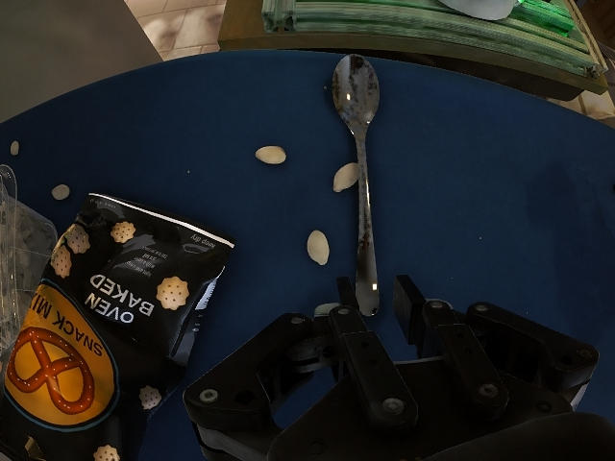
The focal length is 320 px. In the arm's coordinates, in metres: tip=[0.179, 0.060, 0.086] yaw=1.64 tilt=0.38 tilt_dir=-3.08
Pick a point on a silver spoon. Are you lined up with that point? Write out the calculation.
Silver spoon: at (349, 85)
Going straight down, the gripper lands at: (367, 291)
Gap right in the picture ~ -0.002 m
Gap up in the picture ~ 0.139 m
Picture right, in the arm's axes = (cos(yaw), sin(yaw)) = (cos(1.64), sin(1.64)) = (-0.069, 0.998)
Picture up, in the arm's axes = (-sin(yaw), cos(yaw)) = (-0.998, -0.069)
Move = gap right * picture right + gap up * picture up = -0.002 * (-0.069, 0.998) + 0.139 * (-0.998, -0.069) = (-0.139, -0.012) m
Goal = tip + move = (0.179, 0.060) + (-0.139, -0.012) = (0.040, 0.048) m
Distance to move = sqrt((-0.139)**2 + (-0.012)**2) = 0.140 m
Lined up (within 0.02 m)? 0.140 >= 0.02, so no
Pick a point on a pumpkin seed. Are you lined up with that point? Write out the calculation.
Pumpkin seed: at (343, 174)
Going straight down, the gripper lands at: (367, 291)
Gap right in the picture ~ -0.011 m
Gap up in the picture ~ 0.072 m
Picture right, in the arm's axes = (cos(yaw), sin(yaw)) = (cos(1.64), sin(1.64)) = (-0.069, 0.998)
Picture up, in the arm's axes = (-sin(yaw), cos(yaw)) = (-0.998, -0.069)
Move = gap right * picture right + gap up * picture up = -0.011 * (-0.069, 0.998) + 0.072 * (-0.998, -0.069) = (-0.071, -0.016) m
Goal = tip + move = (0.179, 0.060) + (-0.071, -0.016) = (0.108, 0.044) m
Distance to move = sqrt((-0.071)**2 + (-0.016)**2) = 0.073 m
Lined up (within 0.02 m)? 0.073 >= 0.02, so no
